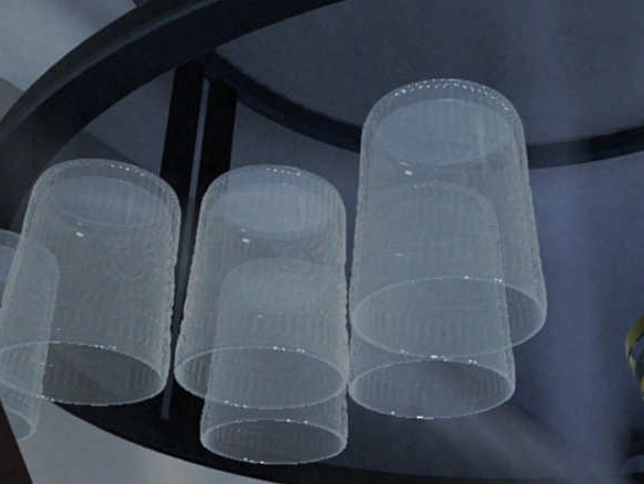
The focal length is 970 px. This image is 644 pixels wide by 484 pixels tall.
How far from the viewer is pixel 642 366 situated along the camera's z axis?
613mm

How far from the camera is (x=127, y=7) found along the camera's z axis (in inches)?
39.73

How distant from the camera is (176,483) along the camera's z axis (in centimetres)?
116.9

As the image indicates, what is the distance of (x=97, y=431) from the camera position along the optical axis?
109.5 centimetres

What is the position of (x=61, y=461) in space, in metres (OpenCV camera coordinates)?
(-0.272, 0.229, 1.046)

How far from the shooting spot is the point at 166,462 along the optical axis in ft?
3.82

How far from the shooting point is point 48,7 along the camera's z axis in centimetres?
101.5

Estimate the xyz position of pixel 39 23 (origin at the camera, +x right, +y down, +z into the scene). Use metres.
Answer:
(-0.295, -0.229, 1.038)

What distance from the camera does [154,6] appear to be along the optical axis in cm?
39.2

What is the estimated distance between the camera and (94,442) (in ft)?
3.57

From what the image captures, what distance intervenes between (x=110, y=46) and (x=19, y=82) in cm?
77.9

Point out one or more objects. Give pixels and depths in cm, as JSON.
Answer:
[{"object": "clear drinking glass", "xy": [430, 207], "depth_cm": 36.7}]
